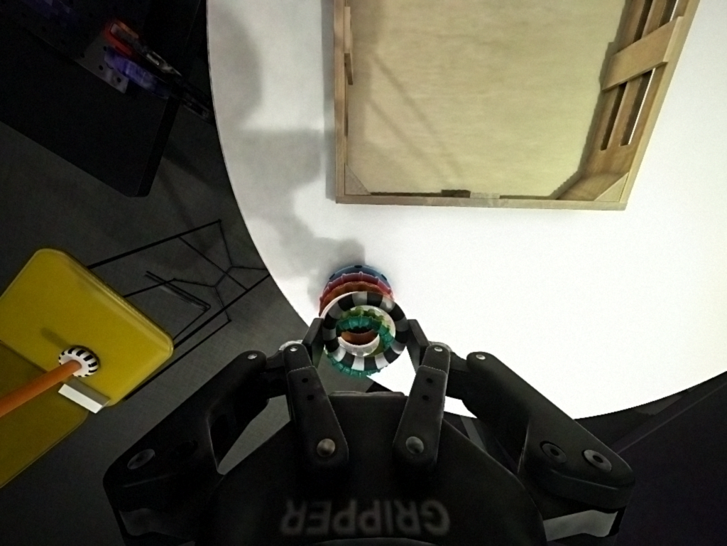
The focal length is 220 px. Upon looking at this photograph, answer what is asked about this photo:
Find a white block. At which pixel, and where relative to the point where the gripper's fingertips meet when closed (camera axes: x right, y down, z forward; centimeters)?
(81,392), offset (-93.5, 35.8, 56.6)

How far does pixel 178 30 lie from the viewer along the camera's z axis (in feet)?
1.008

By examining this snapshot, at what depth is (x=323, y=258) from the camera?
0.978 ft

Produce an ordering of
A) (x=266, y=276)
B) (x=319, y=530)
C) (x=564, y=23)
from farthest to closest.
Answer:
(x=266, y=276), (x=564, y=23), (x=319, y=530)

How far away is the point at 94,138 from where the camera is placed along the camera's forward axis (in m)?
0.351

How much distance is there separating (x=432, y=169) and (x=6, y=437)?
4.262 feet

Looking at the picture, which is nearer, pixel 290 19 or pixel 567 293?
pixel 290 19

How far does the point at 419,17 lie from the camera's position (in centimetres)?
22.2

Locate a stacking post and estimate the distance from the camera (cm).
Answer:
(76,357), 68.6 cm

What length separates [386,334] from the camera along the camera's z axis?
0.192 metres

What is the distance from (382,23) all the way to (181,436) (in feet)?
1.141

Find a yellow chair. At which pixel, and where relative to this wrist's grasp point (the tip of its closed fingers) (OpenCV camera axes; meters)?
(64, 301), offset (-0.890, 0.048, 0.491)

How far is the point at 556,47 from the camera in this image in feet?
0.752

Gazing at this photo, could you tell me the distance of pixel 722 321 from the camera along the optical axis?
1.075ft

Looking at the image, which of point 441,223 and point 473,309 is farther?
point 473,309

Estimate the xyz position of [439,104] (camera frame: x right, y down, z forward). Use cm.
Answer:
(8.5, -18.6, 24.4)

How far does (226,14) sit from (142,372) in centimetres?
98.5

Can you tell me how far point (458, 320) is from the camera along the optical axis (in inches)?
12.84

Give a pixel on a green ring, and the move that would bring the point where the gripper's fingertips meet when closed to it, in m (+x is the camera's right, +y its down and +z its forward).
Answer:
(343, 325), offset (-0.019, 0.008, 0.029)

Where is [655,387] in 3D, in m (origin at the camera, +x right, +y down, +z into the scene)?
(0.482, 0.188, 0.363)

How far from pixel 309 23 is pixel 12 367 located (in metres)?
1.268
